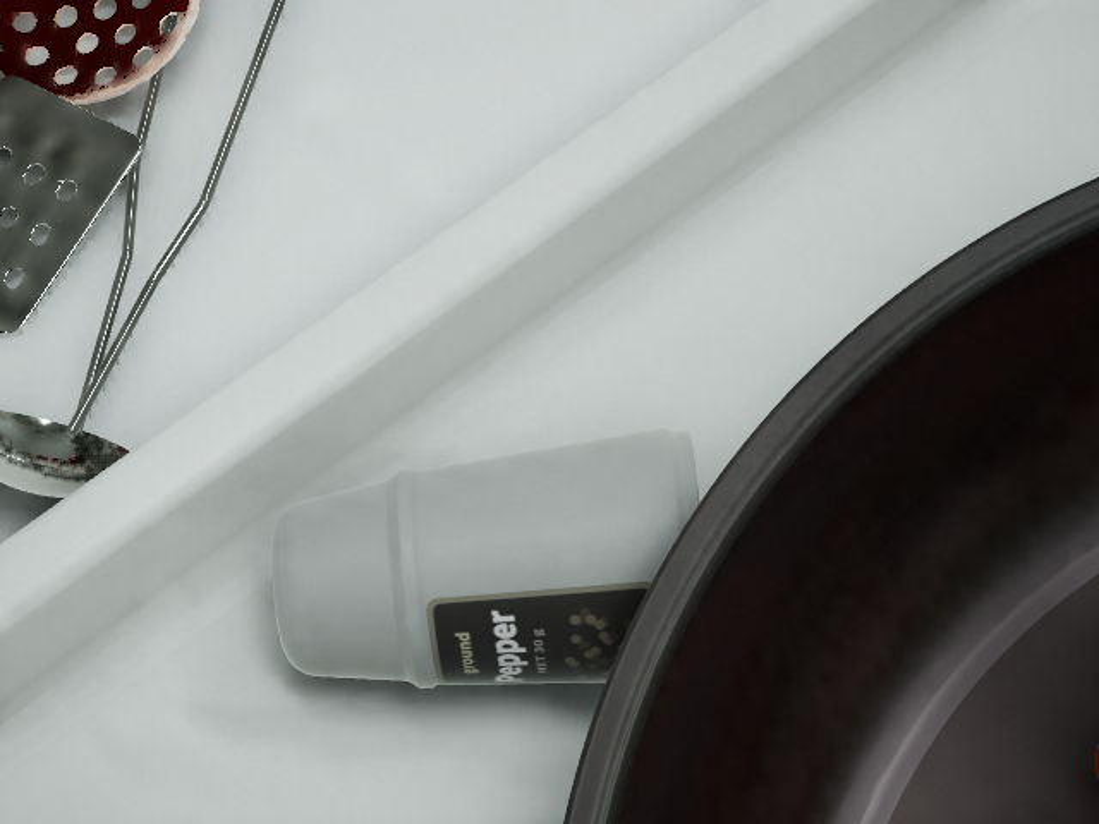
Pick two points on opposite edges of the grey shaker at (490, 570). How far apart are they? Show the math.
Real span ≈ 3.7 cm
Edge pixels: (472, 460), (509, 683)
Span in the image = √((509 - 472)² + (683 - 460)²) = 226 px
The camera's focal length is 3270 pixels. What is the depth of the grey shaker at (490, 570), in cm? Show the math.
Distance = focal length × real span / span in the image = 3270 × 3.7 / 226 = 53.5 cm
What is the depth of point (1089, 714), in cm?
55.3
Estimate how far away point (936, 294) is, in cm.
52.7
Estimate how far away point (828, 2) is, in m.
0.588
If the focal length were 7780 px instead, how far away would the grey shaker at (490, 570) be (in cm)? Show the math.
Distance = focal length × real span / span in the image = 7780 × 3.7 / 226 = 127.4 cm
